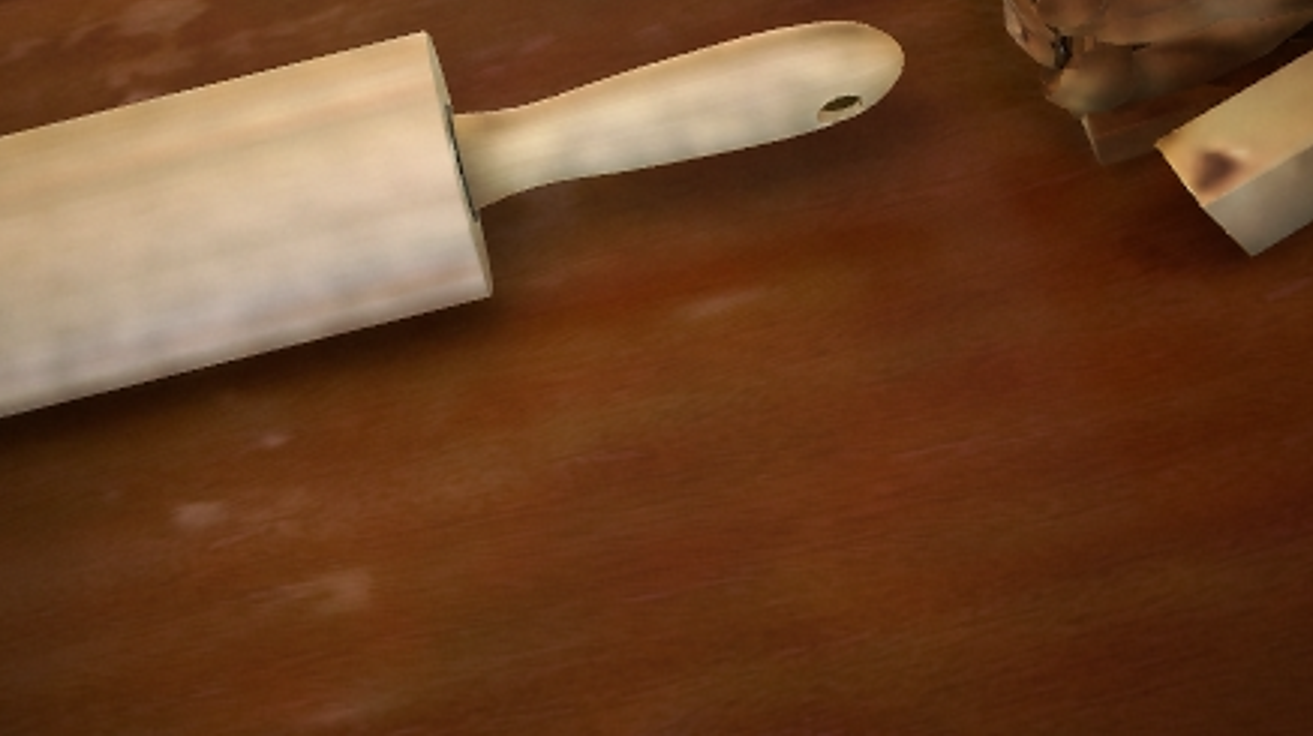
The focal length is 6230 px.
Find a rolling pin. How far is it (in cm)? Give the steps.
Pixel: (362, 211)
Opposite edges: (330, 54), (396, 320)
Span in the image = sqrt((396 - 330)^2 + (320 - 54)^2) = 274 px
True span ≈ 5.7 cm
Depth = focal length * true span / span in the image = 6230 * 5.7 / 274 = 129.6 cm
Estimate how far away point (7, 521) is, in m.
1.302
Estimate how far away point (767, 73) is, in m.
1.296
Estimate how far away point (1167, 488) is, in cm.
124.5
